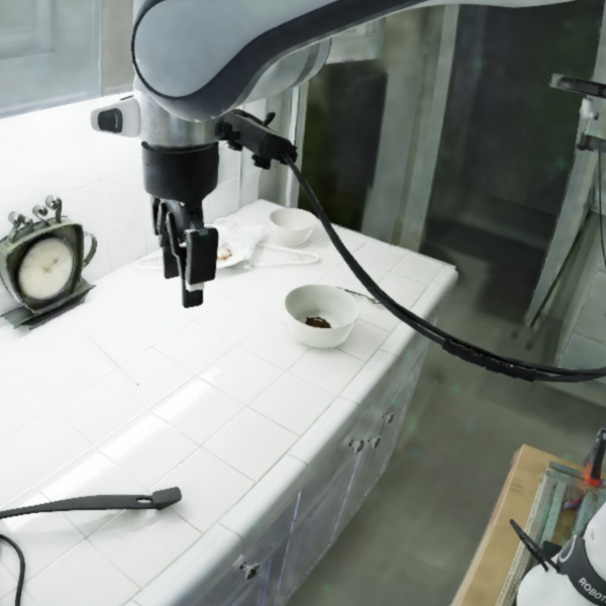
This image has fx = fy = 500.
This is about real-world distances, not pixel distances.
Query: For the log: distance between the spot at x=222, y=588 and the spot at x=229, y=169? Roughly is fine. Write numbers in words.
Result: one hundred one centimetres
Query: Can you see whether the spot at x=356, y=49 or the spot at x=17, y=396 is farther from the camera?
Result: the spot at x=356, y=49
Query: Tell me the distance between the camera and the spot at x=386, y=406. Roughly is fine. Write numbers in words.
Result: one hundred fifteen centimetres
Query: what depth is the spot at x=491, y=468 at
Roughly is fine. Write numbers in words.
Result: one hundred eighty-five centimetres
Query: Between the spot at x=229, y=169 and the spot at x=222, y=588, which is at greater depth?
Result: the spot at x=229, y=169
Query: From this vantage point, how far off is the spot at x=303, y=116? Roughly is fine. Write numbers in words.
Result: one hundred forty-five centimetres
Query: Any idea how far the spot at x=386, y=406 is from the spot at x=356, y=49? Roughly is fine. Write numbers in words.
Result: eighty-one centimetres
